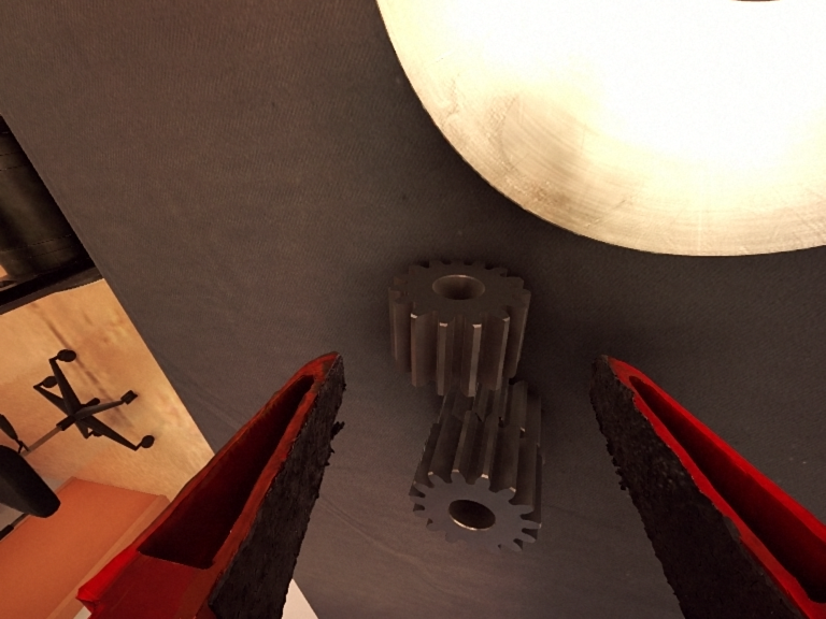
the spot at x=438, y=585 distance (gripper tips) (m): 0.23
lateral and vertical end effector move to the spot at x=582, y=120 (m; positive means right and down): 0.02, -0.06
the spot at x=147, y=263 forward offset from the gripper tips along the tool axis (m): 0.08
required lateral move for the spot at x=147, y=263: left
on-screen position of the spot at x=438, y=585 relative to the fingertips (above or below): below
